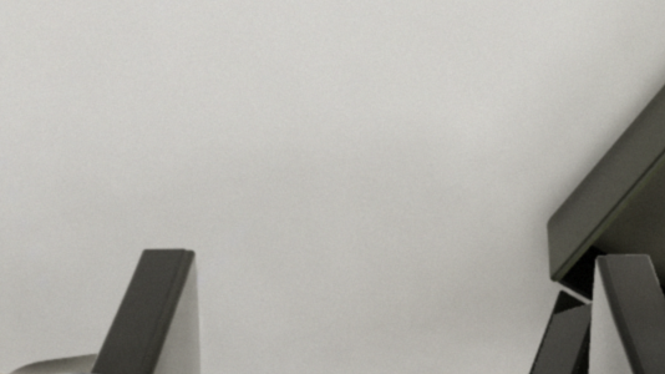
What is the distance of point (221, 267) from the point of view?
19.12 inches

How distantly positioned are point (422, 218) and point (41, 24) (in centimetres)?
13.5

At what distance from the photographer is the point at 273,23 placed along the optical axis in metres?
0.43

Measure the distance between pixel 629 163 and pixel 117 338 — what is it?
0.28 metres

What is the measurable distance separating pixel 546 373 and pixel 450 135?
3.23 inches

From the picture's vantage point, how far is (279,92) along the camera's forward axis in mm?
447

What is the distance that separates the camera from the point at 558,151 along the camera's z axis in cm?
44.9

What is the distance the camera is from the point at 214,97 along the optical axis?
1.478 ft

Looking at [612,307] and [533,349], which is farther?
[533,349]

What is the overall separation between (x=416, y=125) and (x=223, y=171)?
65 mm

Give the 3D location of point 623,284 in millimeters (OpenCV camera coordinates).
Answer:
(36, 12, 179)

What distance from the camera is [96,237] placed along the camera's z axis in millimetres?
484

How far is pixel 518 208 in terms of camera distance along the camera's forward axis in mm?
462

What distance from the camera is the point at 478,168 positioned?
455mm

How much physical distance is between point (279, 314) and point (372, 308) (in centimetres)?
3.2

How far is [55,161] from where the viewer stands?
46.9cm

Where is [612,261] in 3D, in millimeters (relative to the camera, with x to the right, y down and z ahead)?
(36, 10, 185)

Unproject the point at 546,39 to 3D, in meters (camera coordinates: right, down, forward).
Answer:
(0.064, -0.044, 0.429)

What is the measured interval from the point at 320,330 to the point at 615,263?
317mm
